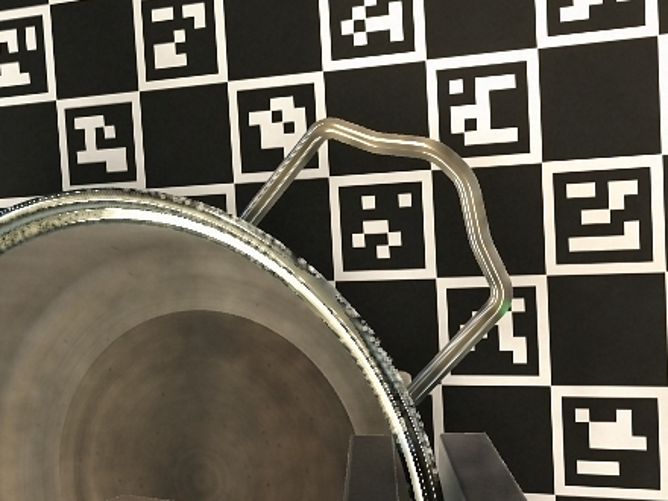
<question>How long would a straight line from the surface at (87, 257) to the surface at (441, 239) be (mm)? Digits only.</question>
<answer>63</answer>
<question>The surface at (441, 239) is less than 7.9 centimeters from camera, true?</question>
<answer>no</answer>
